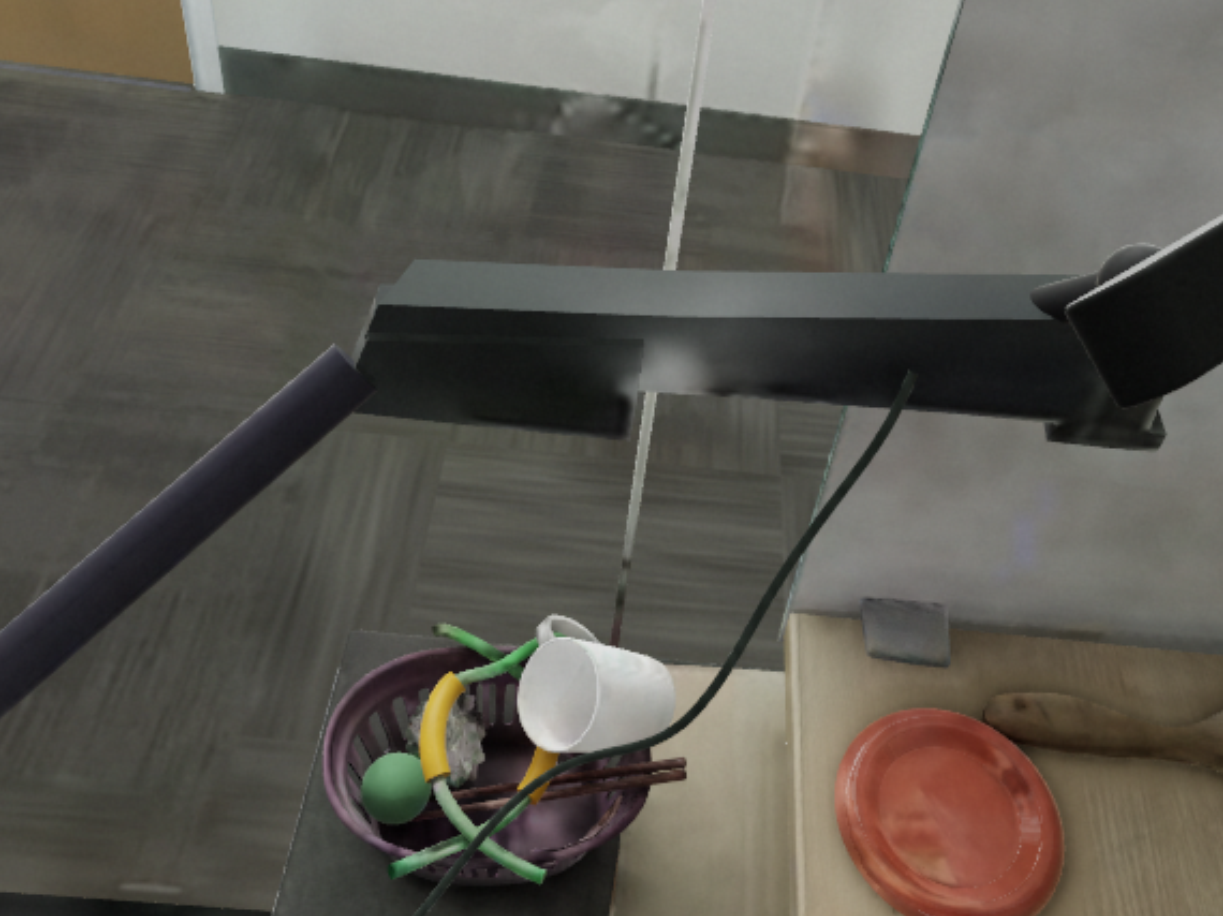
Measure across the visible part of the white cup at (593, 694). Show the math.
Actual size ≈ 7.6 cm
Edge pixels: (565, 752), (616, 648)
Size in the image = sqrt((616 - 565)^2 + (752 - 648)^2) = 116 px
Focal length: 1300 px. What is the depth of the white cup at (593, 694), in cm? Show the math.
Distance = focal length * actual size / size in the image = 1300 * 7.6 / 116 = 85.2 cm
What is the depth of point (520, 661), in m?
0.902
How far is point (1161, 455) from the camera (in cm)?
81.5
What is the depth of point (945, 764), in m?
0.823
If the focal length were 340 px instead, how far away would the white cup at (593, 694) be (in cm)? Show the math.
Distance = focal length * actual size / size in the image = 340 * 7.6 / 116 = 22.3 cm
